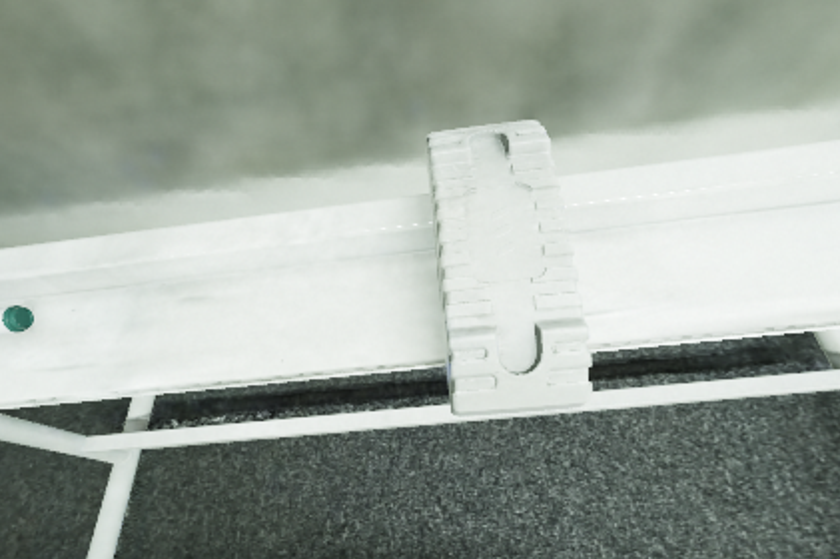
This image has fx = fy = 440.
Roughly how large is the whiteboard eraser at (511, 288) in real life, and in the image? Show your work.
True size ≈ 12.9 cm
Endpoints: (495, 124), (524, 413)
Size in the image = √((524 - 495)² + (413 - 124)²) = 290 px
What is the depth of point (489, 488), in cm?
79.6
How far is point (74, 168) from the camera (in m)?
0.580
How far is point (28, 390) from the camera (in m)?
0.255
